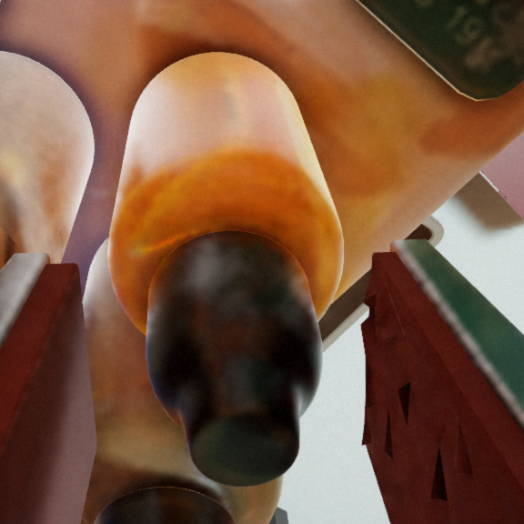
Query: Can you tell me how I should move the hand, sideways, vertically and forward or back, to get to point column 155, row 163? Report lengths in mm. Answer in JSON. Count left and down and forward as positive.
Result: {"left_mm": 8, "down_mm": -14, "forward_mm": 24}
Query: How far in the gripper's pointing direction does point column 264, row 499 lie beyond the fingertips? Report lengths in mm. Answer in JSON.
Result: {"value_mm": 15}
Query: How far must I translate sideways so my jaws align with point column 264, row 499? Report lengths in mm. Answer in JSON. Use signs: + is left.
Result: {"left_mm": -6}
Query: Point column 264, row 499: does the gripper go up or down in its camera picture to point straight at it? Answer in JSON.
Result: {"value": "down"}
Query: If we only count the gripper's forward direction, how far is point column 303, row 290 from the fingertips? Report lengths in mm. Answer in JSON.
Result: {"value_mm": 7}
